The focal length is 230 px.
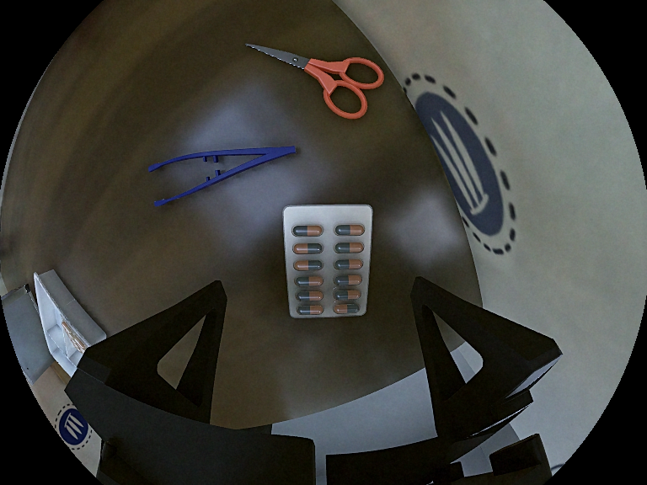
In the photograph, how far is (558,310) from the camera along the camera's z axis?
71 mm

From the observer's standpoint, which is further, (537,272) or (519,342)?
(537,272)

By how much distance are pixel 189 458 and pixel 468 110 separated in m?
0.159

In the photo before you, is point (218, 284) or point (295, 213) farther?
point (295, 213)

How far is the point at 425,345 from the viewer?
0.092m

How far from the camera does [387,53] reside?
108 millimetres

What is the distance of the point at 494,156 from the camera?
0.280ft

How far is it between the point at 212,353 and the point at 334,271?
95mm

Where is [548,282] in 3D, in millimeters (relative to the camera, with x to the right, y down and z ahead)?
(120, 21, 76)

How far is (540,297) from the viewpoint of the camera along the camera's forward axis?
0.285 feet

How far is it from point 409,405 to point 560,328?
1.822 m

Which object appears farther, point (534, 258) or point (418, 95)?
point (418, 95)

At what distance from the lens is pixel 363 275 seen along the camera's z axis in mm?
158

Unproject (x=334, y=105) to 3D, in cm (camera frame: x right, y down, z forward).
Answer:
(0.7, -8.3, 12.0)

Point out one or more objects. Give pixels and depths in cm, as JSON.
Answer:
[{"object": "blue tweezers", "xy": [261, 160], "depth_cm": 12.3}, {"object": "orange scissors", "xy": [317, 70], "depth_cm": 11.2}]

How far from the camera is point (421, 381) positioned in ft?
4.065

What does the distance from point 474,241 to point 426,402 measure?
1872 mm

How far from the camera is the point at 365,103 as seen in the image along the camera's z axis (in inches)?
4.71
